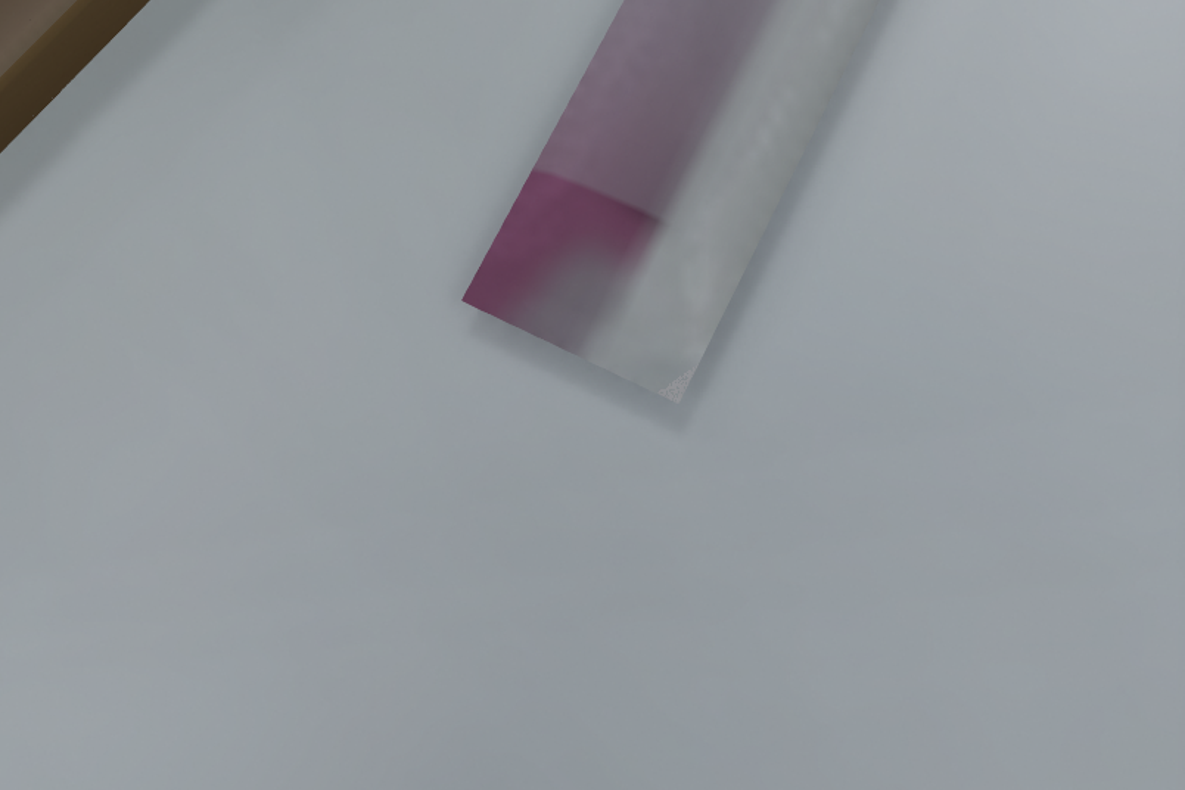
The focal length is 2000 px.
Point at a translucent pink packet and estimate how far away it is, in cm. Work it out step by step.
Pixel: (647, 299)
Edge pixels: (602, 39), (808, 142)
Size in pixels = sqrt((808 - 602)^2 + (142 - 39)^2) = 230 px
True size: about 2.8 cm
Distance = focal length * true size / size in pixels = 2000 * 2.8 / 230 = 24.3 cm
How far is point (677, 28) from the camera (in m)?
0.24
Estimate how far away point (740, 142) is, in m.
0.23
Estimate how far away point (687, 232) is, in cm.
23.2
